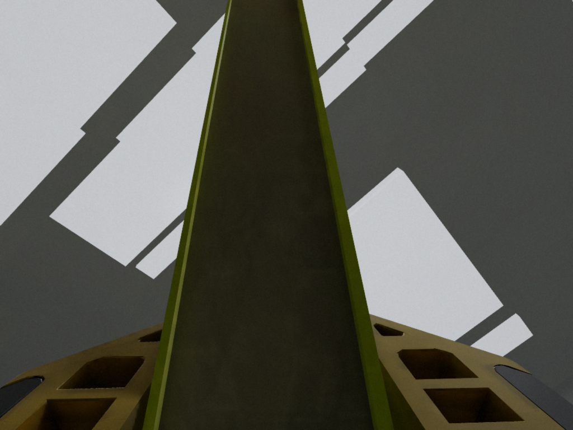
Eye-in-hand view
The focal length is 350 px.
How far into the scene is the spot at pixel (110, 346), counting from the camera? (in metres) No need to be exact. Along the camera's viewing axis, the spot at pixel (110, 346) is 0.07 m out.
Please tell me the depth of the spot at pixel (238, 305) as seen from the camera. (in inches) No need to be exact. The z-distance from the camera to the spot at pixel (238, 305) is 3 in.
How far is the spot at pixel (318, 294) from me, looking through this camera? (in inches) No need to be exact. The range from the camera to the spot at pixel (318, 294) is 3 in.
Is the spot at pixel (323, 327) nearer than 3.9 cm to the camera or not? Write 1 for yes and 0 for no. 0
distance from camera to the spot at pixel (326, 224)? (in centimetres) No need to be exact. The z-distance from the camera to the spot at pixel (326, 224) is 8 cm.
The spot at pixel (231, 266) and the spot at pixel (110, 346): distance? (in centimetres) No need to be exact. Straight-line distance, the spot at pixel (231, 266) to the spot at pixel (110, 346): 3 cm.
